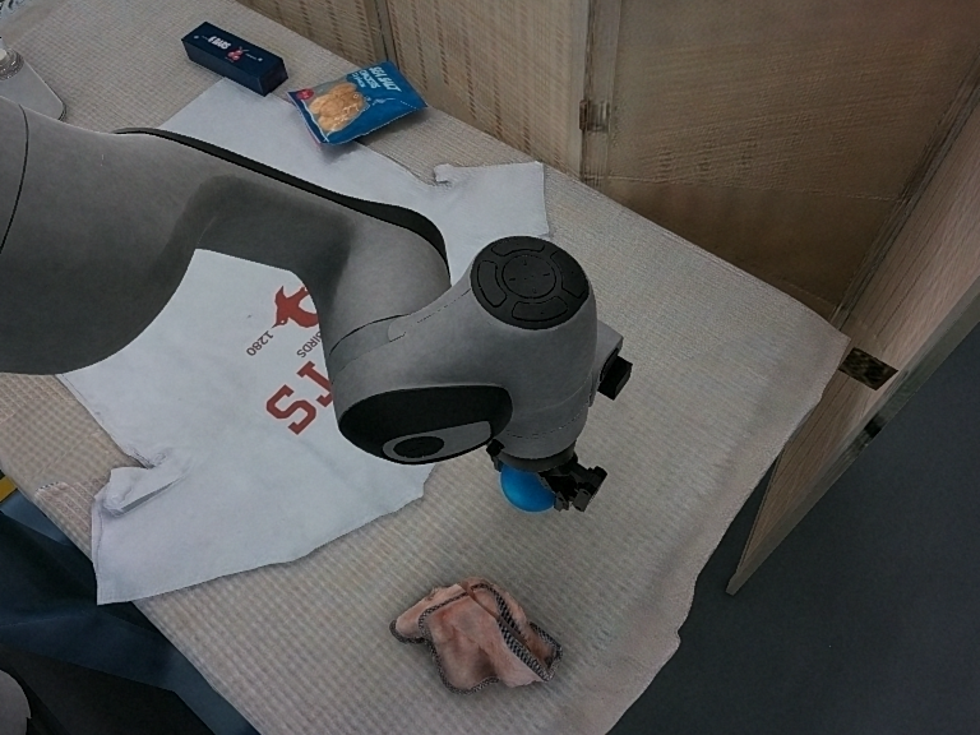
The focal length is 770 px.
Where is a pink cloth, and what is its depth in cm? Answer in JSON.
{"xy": [491, 646], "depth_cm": 69.9}
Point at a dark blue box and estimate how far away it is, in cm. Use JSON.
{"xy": [243, 70], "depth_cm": 110.8}
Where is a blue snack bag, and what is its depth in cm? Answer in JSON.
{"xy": [375, 100], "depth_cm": 104.4}
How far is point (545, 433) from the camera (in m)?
0.544
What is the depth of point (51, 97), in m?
1.117
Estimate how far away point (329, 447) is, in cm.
84.5
